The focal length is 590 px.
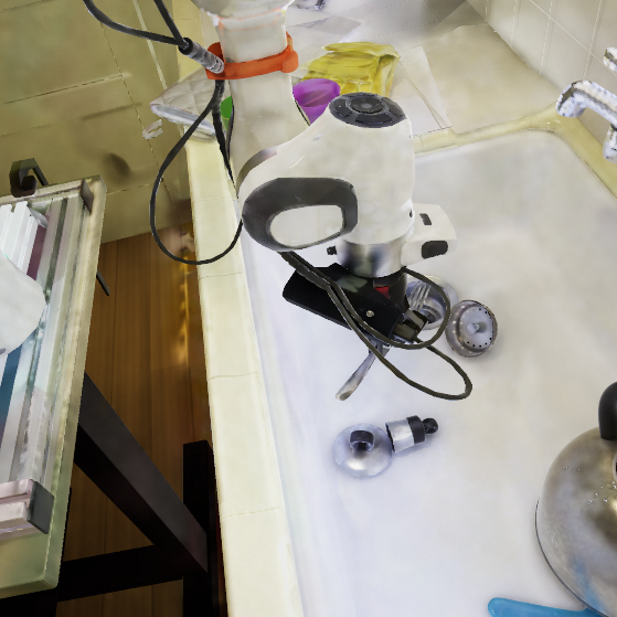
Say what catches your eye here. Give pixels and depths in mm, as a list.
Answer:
- sink strainer (466, 330): 839 mm
- blue utensil (534, 616): 594 mm
- silver fork (361, 372): 775 mm
- lid (364, 446): 741 mm
- faucet spout (585, 92): 571 mm

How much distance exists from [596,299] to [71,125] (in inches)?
67.61

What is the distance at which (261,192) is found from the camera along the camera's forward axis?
0.540 m

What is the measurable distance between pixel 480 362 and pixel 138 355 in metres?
1.329

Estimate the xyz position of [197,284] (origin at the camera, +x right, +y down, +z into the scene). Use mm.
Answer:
(-390, -85, 2062)

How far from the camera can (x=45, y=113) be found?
6.142 ft

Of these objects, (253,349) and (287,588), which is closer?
(287,588)

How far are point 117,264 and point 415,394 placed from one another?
166.0 cm

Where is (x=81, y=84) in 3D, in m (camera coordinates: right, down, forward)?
(-0.706, -0.695, 1.837)

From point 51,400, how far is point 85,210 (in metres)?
0.328

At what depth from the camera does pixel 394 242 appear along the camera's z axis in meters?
0.606

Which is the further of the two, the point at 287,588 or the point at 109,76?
the point at 109,76

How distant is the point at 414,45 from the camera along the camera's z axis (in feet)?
3.463

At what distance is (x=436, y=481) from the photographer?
713mm

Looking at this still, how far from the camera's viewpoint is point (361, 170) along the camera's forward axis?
1.774 ft

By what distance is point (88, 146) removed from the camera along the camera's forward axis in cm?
199.0

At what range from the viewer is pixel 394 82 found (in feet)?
3.235

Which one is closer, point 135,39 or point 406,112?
point 406,112
